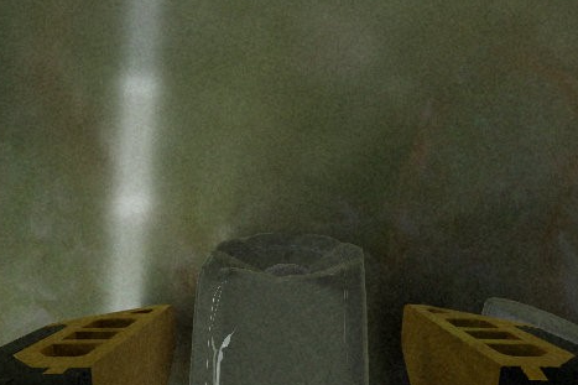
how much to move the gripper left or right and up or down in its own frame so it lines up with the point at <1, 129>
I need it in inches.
You'd move 4.4 inches left and 2.0 inches up.
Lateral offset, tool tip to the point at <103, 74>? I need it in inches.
Around 2.7 inches left.
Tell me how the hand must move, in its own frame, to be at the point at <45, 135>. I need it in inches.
Go 3.7 inches left, 1.9 inches up and 1.9 inches forward.
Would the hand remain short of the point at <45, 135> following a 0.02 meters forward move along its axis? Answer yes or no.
Yes
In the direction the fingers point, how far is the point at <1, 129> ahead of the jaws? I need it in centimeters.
About 5.1 centimeters.
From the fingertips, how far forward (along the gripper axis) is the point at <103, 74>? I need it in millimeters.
It's 48 millimeters.
